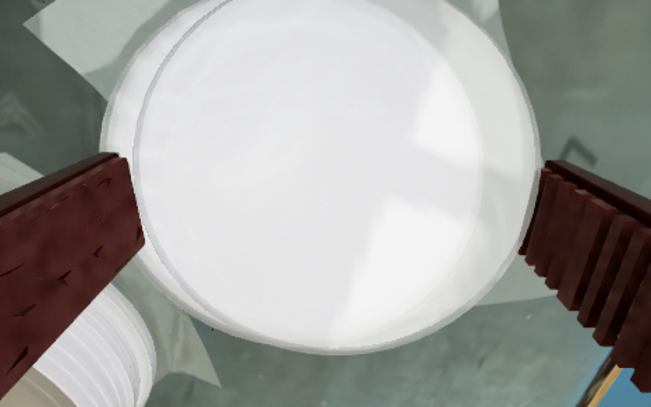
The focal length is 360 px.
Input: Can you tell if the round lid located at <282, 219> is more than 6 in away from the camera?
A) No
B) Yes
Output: A) No
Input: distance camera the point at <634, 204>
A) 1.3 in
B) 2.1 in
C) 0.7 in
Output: B) 2.1 in
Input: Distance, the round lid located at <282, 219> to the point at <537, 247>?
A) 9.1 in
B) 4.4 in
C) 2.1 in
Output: C) 2.1 in
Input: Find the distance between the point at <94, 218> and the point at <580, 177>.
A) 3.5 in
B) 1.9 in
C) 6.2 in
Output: A) 3.5 in
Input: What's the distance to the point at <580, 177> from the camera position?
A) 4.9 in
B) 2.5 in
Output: B) 2.5 in
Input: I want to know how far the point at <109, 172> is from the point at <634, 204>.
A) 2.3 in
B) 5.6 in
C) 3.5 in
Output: C) 3.5 in
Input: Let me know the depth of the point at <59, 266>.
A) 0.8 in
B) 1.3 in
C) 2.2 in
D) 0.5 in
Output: C) 2.2 in
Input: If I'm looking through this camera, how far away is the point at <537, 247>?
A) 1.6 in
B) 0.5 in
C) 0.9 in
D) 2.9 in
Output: D) 2.9 in
